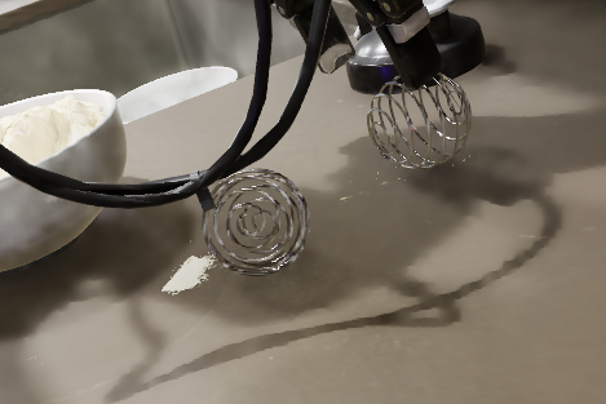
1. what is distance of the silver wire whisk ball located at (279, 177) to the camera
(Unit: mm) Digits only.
534
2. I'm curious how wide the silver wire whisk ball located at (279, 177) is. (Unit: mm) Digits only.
53
